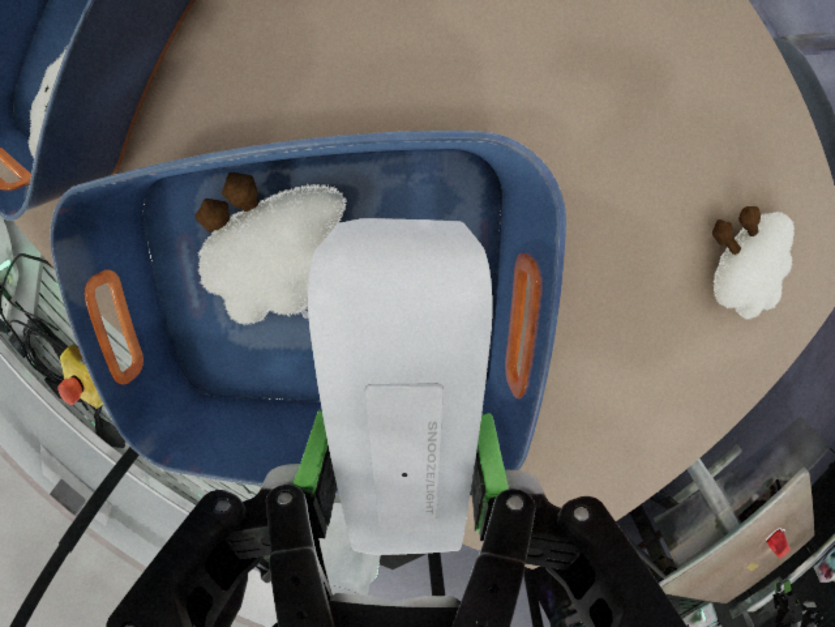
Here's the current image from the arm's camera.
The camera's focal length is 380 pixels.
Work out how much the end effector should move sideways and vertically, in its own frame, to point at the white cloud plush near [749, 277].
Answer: 26.3 cm right, 3.8 cm up.
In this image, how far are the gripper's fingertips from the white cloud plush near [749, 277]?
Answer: 28.2 cm.
